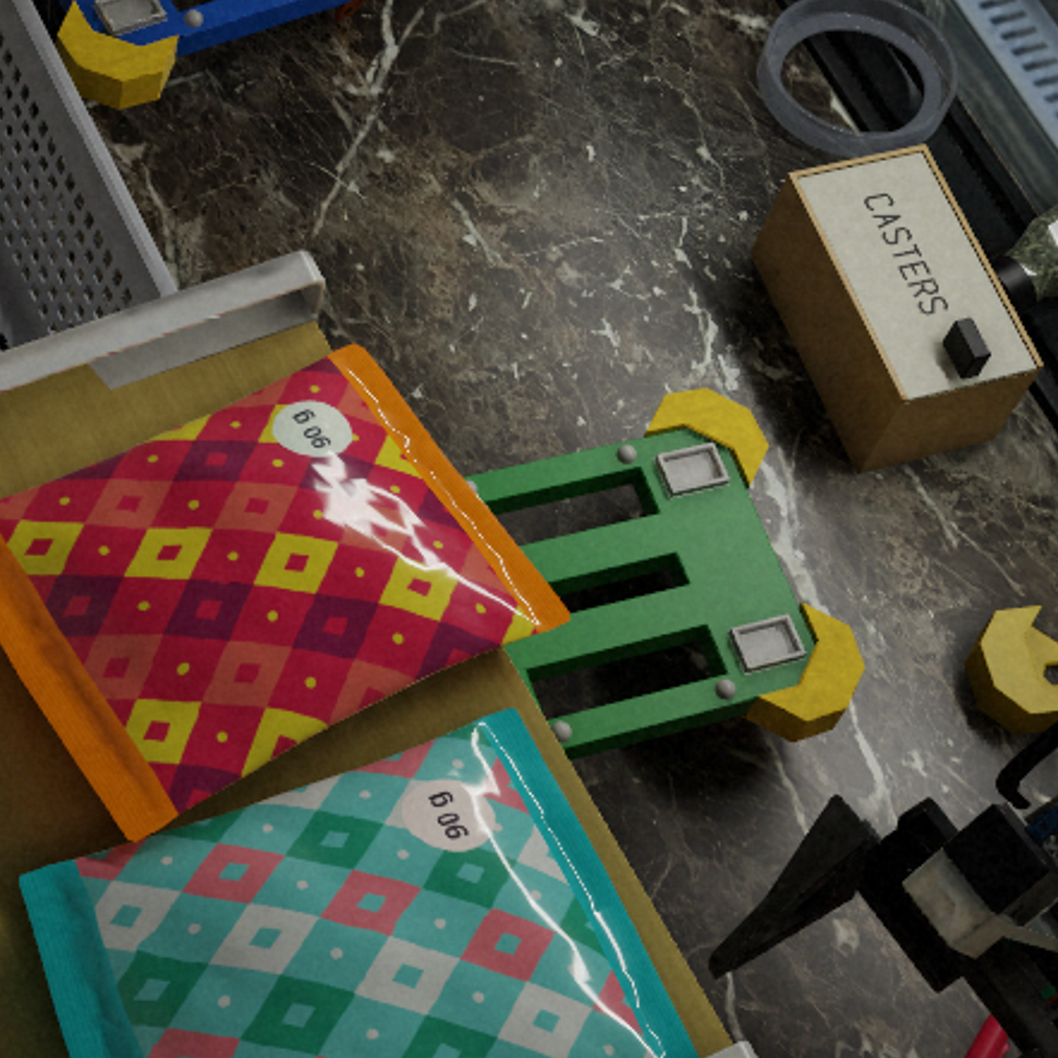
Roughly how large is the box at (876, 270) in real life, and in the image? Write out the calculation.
True size: about 15.1 cm
Edges: (824, 165), (965, 447)
Size in pixels = sqrt((965 - 824)^2 + (447 - 165)^2) = 315 px
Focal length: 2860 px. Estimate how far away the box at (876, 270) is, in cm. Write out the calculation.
Depth = focal length * true size / size in pixels = 2860 * 15.1 / 315 = 137.1 cm
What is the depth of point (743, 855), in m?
1.235
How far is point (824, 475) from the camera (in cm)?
135.2
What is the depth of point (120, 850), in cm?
81.1
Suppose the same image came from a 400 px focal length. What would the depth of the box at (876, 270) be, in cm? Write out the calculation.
Depth = focal length * true size / size in pixels = 400 * 15.1 / 315 = 19.2 cm
